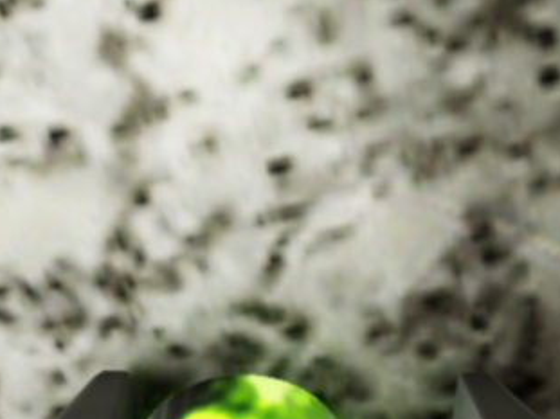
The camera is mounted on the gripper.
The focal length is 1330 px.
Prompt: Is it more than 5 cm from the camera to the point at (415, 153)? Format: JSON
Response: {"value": true}

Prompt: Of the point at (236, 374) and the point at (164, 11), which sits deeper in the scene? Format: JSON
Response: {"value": "point at (236, 374)"}

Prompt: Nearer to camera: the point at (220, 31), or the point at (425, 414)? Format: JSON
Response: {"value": "point at (220, 31)"}

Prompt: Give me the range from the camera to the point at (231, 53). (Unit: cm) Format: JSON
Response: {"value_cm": 11.1}

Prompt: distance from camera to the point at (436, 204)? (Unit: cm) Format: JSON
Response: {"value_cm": 11.9}

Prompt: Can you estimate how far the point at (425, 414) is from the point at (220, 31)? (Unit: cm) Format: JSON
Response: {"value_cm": 4.6}

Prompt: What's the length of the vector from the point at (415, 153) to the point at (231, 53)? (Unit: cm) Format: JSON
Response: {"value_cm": 1.9}

